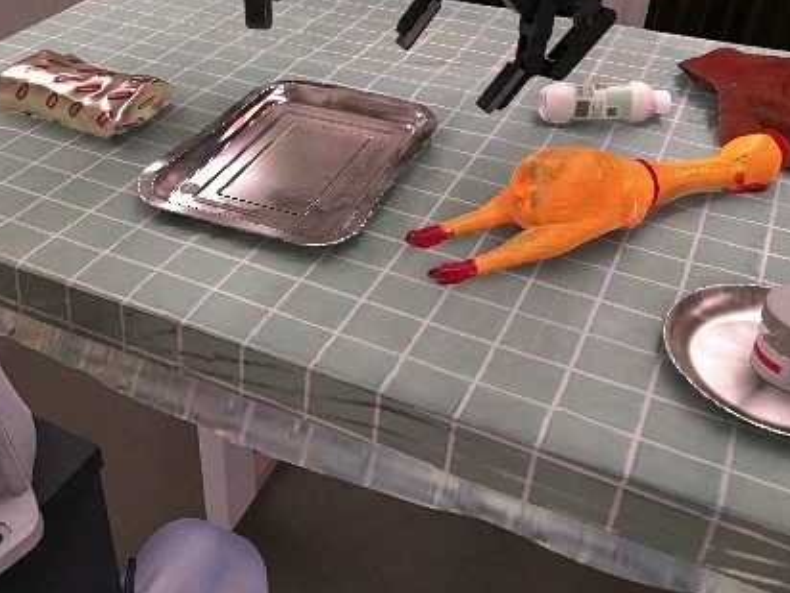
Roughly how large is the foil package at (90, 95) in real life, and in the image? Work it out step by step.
True size: about 15.7 cm
Edge pixels: (0, 72), (155, 113)
Size in pixels = sqrt((155 - 0)^2 + (113 - 72)^2) = 160 px
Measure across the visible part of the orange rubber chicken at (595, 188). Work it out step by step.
True size: about 6.3 cm
Edge pixels: (583, 148), (608, 230)
Size in pixels = sqrt((608 - 583)^2 + (230 - 148)^2) = 86 px
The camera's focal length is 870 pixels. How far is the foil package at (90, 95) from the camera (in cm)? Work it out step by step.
Depth = focal length * true size / size in pixels = 870 * 15.7 / 160 = 85.4 cm
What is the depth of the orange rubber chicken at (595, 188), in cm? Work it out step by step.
Depth = focal length * true size / size in pixels = 870 * 6.3 / 86 = 63.7 cm
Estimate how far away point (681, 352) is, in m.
0.55
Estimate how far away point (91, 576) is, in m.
0.53
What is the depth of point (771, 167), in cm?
69.9
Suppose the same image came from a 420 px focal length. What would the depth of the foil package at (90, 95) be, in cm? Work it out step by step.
Depth = focal length * true size / size in pixels = 420 * 15.7 / 160 = 41.2 cm
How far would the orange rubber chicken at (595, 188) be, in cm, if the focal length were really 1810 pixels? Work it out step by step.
Depth = focal length * true size / size in pixels = 1810 * 6.3 / 86 = 132.6 cm
